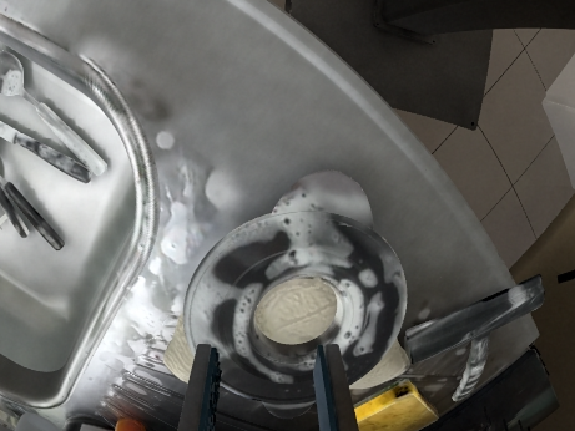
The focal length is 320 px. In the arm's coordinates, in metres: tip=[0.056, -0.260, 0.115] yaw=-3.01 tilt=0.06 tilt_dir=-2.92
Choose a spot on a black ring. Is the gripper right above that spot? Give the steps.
Black ring: pixel (337, 243)
Spot straight below the gripper: (262, 292)
Offset right in the picture ≈ 0.039 m
Offset up in the picture ≈ 0.028 m
Picture right, in the arm's axes = (cos(yaw), sin(yaw)) = (cos(-3.01), sin(-3.01)) = (-0.991, -0.131)
Picture up, in the arm's axes = (-sin(yaw), cos(yaw)) = (0.131, -0.991)
Move = offset right × picture right + offset up × picture up = 0.039 × (-0.991, -0.131) + 0.028 × (0.131, -0.991) = (-0.035, -0.033) m
New position = tip + move = (0.056, -0.260) + (-0.035, -0.033) = (0.021, -0.293) m
Length of the move = √((-0.035)² + (-0.033)²) = 0.048 m
Lined up (within 0.02 m)? 0.048 ≥ 0.02, so no
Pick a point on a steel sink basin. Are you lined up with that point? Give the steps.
Steel sink basin: pixel (145, 229)
Spot straight below the gripper: (262, 292)
Offset right in the picture ≈ -0.064 m
Offset up in the picture ≈ 0.032 m
Picture right, in the arm's axes = (cos(yaw), sin(yaw)) = (cos(-3.01), sin(-3.01)) = (-0.991, -0.131)
Picture up, in the arm's axes = (-sin(yaw), cos(yaw)) = (0.131, -0.991)
Move = offset right × picture right + offset up × picture up = -0.064 × (-0.991, -0.131) + 0.032 × (0.131, -0.991) = (0.068, -0.023) m
New position = tip + move = (0.056, -0.260) + (0.068, -0.023) = (0.124, -0.283) m
Length of the move = √(0.068² + (-0.023)²) = 0.072 m
Lined up (within 0.02 m)? 0.072 ≥ 0.02, so no
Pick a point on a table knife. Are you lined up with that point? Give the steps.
Table knife: pixel (70, 170)
Spot straight below the gripper: (262, 292)
Offset right in the picture ≈ -0.182 m
Offset up in the picture ≈ 0.042 m
Picture right, in the arm's axes = (cos(yaw), sin(yaw)) = (cos(-3.01), sin(-3.01)) = (-0.991, -0.131)
Picture up, in the arm's axes = (-sin(yaw), cos(yaw)) = (0.131, -0.991)
Move = offset right × picture right + offset up × picture up = -0.182 × (-0.991, -0.131) + 0.042 × (0.131, -0.991) = (0.186, -0.018) m
New position = tip + move = (0.056, -0.260) + (0.186, -0.018) = (0.242, -0.278) m
Length of the move = √(0.186² + (-0.018)²) = 0.187 m
Lined up (within 0.02 m)? 0.187 ≥ 0.02, so no
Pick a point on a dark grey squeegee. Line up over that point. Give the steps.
Dark grey squeegee: pixel (483, 312)
Spot straight below the gripper: (262, 292)
Offset right in the picture ≈ 0.180 m
Offset up in the picture ≈ -0.043 m
Picture right, in the arm's axes = (cos(yaw), sin(yaw)) = (cos(-3.01), sin(-3.01)) = (-0.991, -0.131)
Picture up, in the arm's axes = (-sin(yaw), cos(yaw)) = (0.131, -0.991)
Move = offset right × picture right + offset up × picture up = 0.180 × (-0.991, -0.131) + (-0.043) × (0.131, -0.991) = (-0.184, 0.019) m
New position = tip + move = (0.056, -0.260) + (-0.184, 0.019) = (-0.128, -0.241) m
Length of the move = √((-0.184)² + 0.019²) = 0.185 m
Already lined up (within 0.02 m)? 0.185 ≥ 0.02, so no
